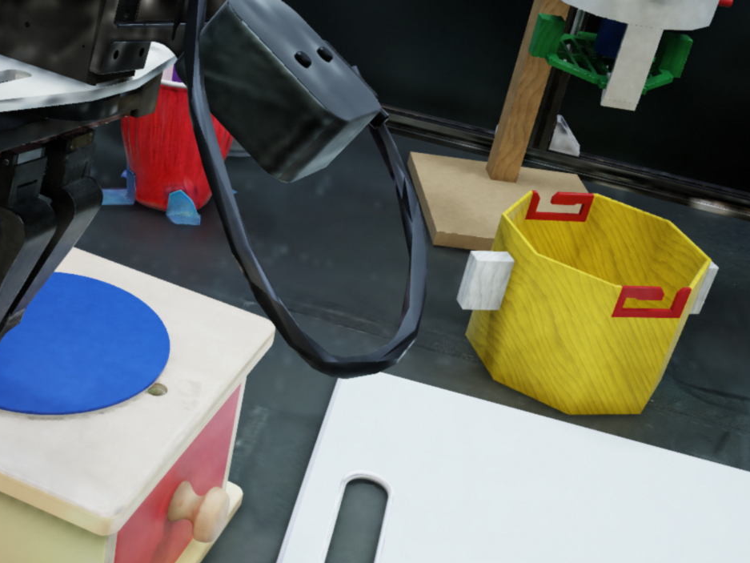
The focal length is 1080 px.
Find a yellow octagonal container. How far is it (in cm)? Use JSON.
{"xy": [531, 300], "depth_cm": 64.0}
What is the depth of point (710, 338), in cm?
76.3
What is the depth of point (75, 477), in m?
0.38
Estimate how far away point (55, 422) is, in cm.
40.5
